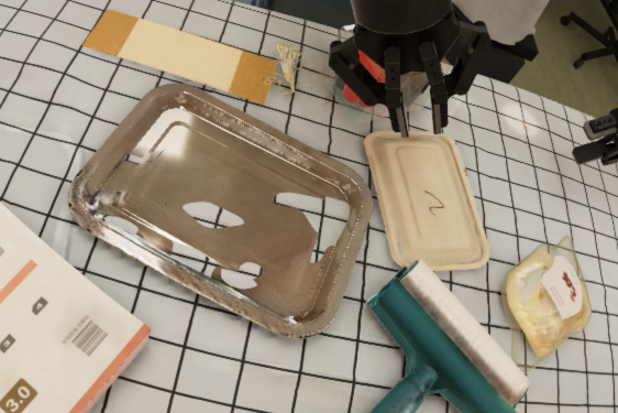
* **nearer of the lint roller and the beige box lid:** the lint roller
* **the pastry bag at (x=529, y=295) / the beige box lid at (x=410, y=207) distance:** 15.2 centimeters
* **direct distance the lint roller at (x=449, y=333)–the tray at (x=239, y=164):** 24.7 centimeters
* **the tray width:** 25.0 centimeters
